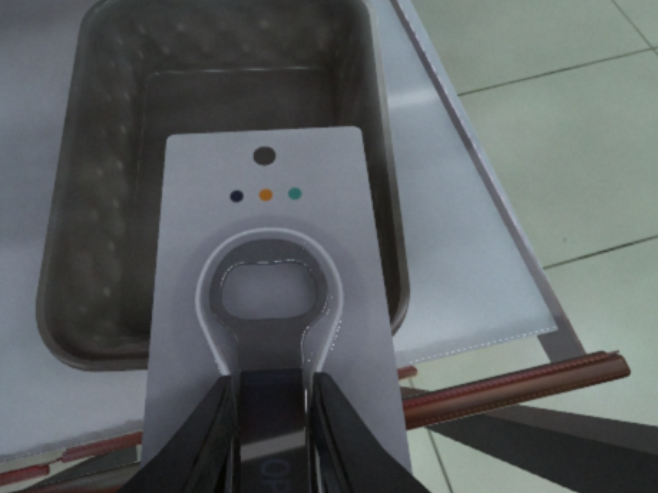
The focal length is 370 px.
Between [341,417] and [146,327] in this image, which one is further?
[146,327]

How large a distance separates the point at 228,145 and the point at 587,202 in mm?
1306

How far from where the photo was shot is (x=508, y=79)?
130.3cm

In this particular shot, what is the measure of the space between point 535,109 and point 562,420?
3.928ft

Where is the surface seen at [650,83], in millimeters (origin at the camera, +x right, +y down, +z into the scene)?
(1033, -541, 1355)

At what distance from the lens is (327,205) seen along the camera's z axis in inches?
4.91

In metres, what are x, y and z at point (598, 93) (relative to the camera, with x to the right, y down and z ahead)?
(0.858, -0.504, 1.320)

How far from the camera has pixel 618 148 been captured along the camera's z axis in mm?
1256

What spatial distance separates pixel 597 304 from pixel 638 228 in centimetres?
27.8

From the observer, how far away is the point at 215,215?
11.9 cm

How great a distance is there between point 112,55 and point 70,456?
483 millimetres

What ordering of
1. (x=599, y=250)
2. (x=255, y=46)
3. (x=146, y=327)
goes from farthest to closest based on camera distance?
(x=599, y=250) → (x=255, y=46) → (x=146, y=327)

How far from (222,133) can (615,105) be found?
1567 mm

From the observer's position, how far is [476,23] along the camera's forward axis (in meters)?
1.37

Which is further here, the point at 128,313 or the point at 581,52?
the point at 581,52

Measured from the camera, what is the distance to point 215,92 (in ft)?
0.93

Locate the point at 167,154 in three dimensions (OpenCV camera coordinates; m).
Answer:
(-0.060, -0.034, 0.124)

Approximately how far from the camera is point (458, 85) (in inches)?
50.16

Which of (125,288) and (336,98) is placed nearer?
(125,288)

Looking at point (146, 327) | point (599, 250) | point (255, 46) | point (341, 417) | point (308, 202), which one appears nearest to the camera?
point (341, 417)

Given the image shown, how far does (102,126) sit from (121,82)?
0.05 m

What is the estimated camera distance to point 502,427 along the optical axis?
1.259 feet

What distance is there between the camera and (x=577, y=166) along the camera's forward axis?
1.22 meters
